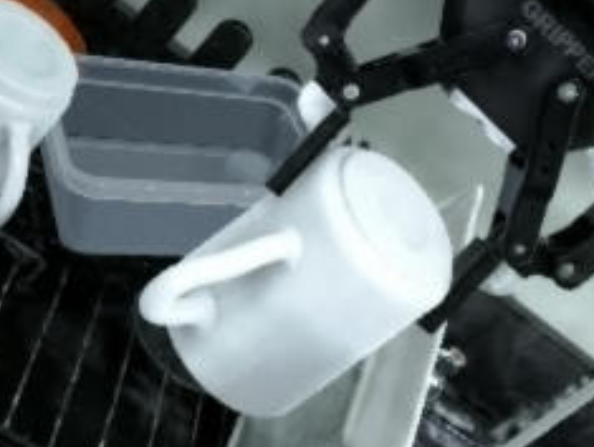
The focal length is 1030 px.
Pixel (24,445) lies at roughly 36.7 cm from the camera.
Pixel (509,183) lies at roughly 36.8 cm from the camera.
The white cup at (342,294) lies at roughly 33.9 cm from the camera.
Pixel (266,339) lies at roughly 35.6 cm from the camera.
